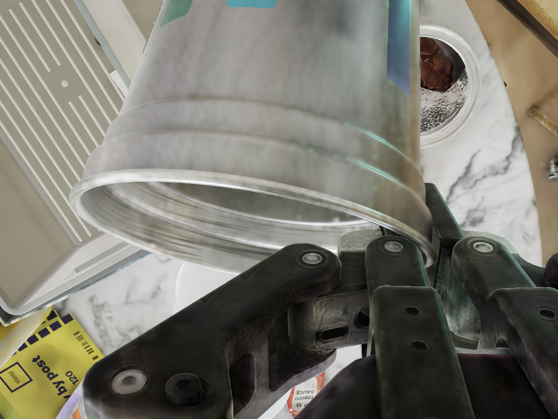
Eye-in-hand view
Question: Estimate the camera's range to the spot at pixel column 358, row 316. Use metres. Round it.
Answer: Around 0.12 m.

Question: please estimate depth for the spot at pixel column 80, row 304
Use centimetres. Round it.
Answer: Roughly 50 cm from the viewpoint.

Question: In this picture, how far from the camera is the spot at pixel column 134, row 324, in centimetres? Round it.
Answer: The depth is 50 cm.

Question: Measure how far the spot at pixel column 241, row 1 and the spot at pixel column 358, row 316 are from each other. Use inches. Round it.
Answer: Roughly 3 in.

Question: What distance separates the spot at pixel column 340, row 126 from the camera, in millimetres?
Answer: It's about 115 mm away.

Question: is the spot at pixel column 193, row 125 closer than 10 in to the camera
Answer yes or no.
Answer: Yes.

